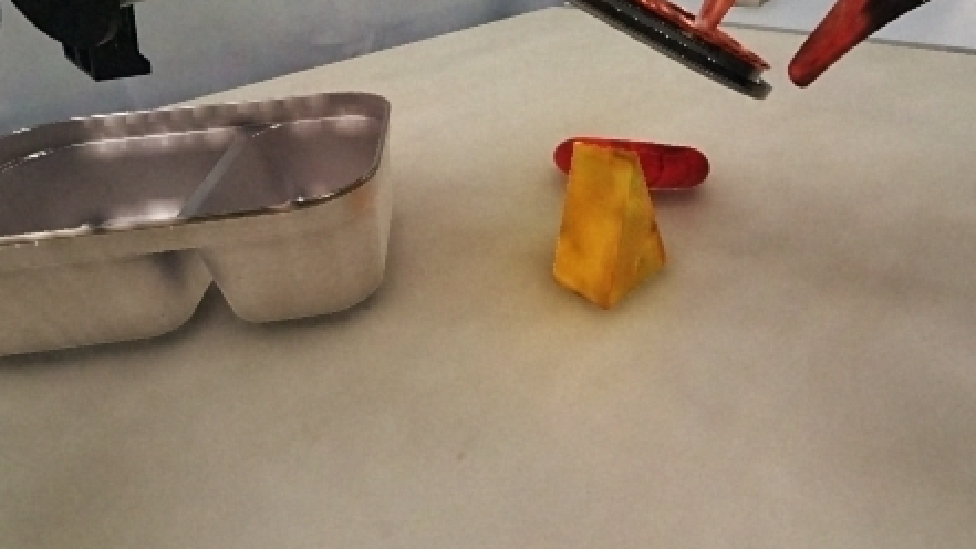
Q: will need to grip the yellow cheese at column 609, row 215, how wide is it
Give it in meters.
A: 0.047 meters
Q: At what distance from the camera does the steel lunch box at column 140, row 237 appear (meters)?
A: 0.218 meters
Q: How long is the yellow cheese at column 609, row 215 physically (meters)?
A: 0.070 meters
